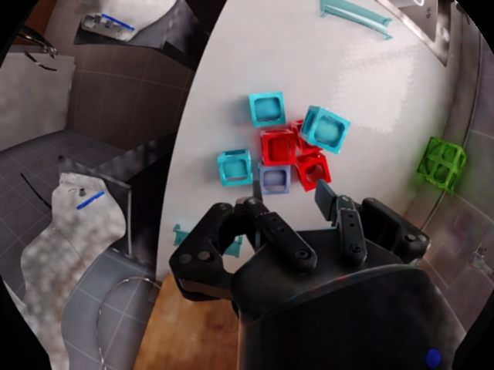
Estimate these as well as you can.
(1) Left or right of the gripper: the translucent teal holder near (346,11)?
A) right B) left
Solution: A) right
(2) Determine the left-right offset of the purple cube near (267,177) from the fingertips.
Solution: Left by 0.9 cm.
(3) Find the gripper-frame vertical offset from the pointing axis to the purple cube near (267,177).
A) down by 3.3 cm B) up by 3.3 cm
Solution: A) down by 3.3 cm
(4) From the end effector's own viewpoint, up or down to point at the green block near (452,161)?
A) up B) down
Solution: A) up
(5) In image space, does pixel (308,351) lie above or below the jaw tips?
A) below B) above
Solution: A) below
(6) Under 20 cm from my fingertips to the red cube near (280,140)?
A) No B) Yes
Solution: B) Yes
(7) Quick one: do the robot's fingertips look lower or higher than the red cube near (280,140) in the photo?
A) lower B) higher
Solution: A) lower
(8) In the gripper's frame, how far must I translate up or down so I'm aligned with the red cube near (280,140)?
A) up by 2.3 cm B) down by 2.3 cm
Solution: A) up by 2.3 cm
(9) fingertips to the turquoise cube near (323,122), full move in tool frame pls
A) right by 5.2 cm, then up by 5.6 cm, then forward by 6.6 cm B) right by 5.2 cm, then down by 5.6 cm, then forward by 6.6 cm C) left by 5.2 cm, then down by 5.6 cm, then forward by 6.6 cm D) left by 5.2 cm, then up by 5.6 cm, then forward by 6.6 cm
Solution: A) right by 5.2 cm, then up by 5.6 cm, then forward by 6.6 cm
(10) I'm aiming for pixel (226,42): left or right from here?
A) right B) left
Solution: B) left
